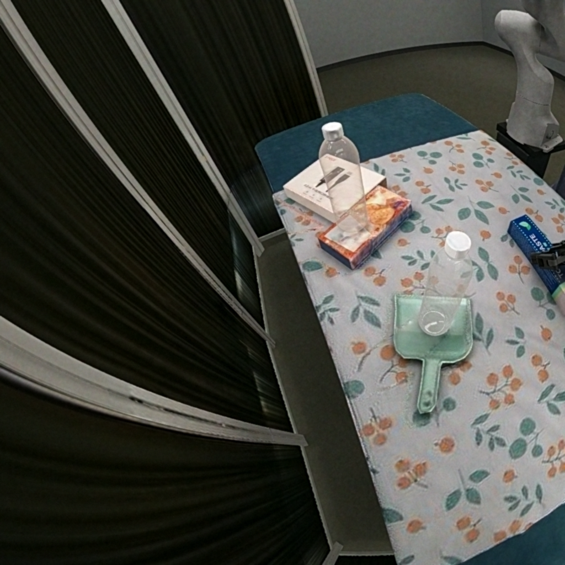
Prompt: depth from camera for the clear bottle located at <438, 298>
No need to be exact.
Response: 33 cm.

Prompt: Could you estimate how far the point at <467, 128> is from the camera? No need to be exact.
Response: 68 cm.

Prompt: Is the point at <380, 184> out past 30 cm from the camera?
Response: Yes.

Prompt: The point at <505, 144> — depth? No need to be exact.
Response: 62 cm.

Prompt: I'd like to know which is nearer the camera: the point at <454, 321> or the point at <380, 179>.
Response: The point at <454, 321>.

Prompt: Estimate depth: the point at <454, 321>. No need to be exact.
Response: 42 cm.

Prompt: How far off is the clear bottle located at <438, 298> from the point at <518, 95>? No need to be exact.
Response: 73 cm.

